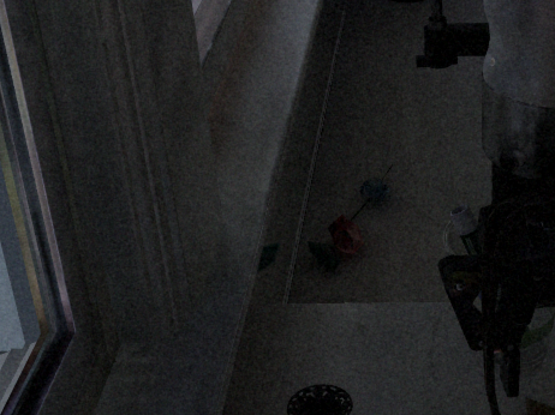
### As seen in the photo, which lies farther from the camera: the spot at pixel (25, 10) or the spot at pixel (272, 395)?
The spot at pixel (272, 395) lies farther out.

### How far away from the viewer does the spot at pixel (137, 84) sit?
The depth is 30.0 inches.

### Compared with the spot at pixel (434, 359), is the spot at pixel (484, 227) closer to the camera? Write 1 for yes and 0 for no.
1

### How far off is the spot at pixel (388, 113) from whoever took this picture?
It's 68.2 inches away.

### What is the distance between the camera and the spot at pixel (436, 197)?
Roughly 59.9 inches.

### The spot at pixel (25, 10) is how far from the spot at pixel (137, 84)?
They're about 3.7 inches apart.

